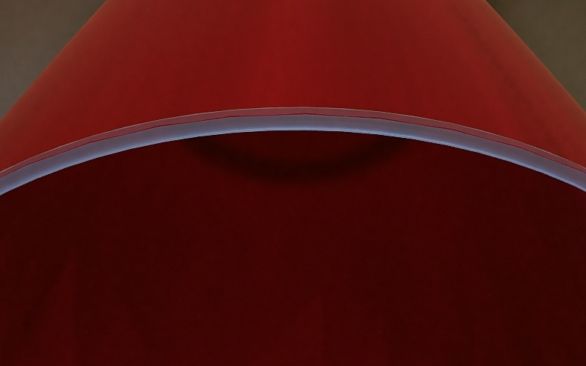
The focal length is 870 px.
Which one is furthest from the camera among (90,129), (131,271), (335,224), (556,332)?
(335,224)

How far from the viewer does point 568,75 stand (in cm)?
15.3

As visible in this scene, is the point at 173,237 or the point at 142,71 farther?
the point at 173,237

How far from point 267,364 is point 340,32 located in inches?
2.99

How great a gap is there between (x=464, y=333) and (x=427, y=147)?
37 millimetres

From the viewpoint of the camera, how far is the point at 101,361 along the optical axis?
11.6 cm

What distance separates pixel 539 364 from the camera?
10.9cm

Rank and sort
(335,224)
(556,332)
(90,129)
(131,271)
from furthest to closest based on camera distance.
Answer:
(335,224), (131,271), (556,332), (90,129)

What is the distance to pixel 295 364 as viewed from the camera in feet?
0.43

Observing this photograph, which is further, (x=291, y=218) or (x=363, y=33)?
(x=291, y=218)

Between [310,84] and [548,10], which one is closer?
[310,84]

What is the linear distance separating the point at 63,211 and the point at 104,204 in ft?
0.04

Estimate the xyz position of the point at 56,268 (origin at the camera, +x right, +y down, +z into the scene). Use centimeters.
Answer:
(-3.1, 1.1, 11.4)

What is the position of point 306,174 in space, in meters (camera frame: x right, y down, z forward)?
(0.002, -0.002, 0.157)

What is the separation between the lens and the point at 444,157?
0.14 m

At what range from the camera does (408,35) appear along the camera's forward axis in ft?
0.22

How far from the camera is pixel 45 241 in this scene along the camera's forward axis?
11.3cm

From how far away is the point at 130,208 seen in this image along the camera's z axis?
13.4 cm

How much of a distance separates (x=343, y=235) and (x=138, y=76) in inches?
3.54

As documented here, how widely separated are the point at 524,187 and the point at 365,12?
0.06m

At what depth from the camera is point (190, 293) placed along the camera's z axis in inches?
5.26

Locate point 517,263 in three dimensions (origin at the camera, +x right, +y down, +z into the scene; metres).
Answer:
(0.030, 0.011, 0.118)
